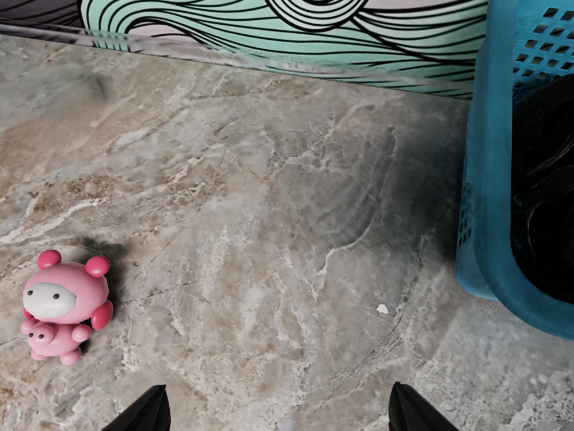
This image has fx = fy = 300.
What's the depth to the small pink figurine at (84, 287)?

Around 21.1 cm

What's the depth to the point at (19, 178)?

Around 28.2 cm

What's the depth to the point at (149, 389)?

Around 7.9 cm

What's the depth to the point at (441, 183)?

Around 27.9 cm

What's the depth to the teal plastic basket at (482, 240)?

Around 15.1 cm

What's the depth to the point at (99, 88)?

Around 32.1 cm

